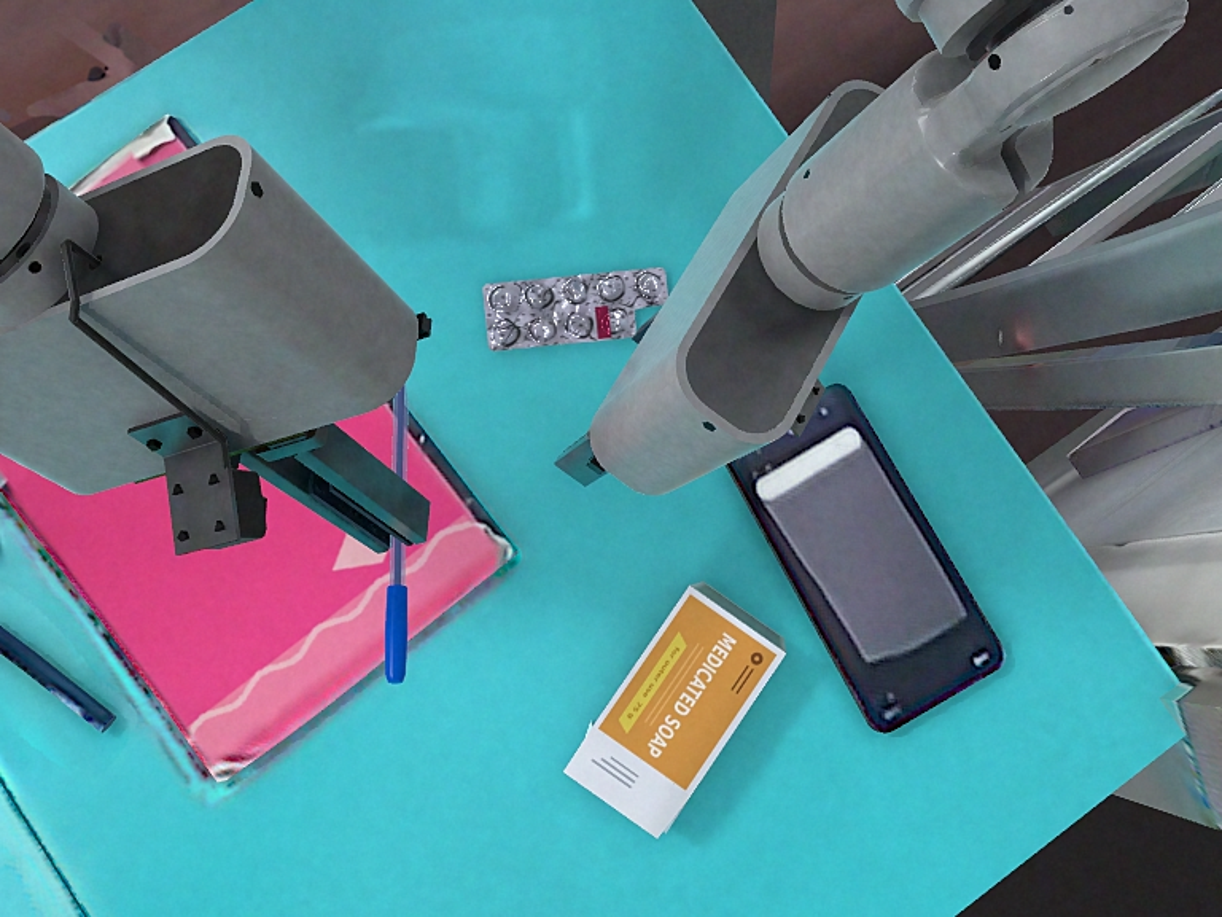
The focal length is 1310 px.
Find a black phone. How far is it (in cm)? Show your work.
Pixel: (807, 491)
Edge pixels: (797, 596), (927, 519)
Apparent size = √((927 - 797)² + (596 - 519)²) = 151 px
Actual size ≈ 7.9 cm
Distance from the camera = focal length × actual size / apparent size = 1310 × 7.9 / 151 = 68.5 cm
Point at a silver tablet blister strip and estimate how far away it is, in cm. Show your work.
Pixel: (551, 320)
Edge pixels: (573, 275), (580, 341)
Apparent size = √((580 - 573)² + (341 - 275)²) = 66 px
Actual size ≈ 3.5 cm
Distance from the camera = focal length × actual size / apparent size = 1310 × 3.5 / 66 = 69.5 cm
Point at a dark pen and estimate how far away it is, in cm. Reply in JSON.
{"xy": [58, 685], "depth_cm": 64.7}
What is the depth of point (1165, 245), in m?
0.602
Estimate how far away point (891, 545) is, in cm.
67.5
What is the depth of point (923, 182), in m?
0.383
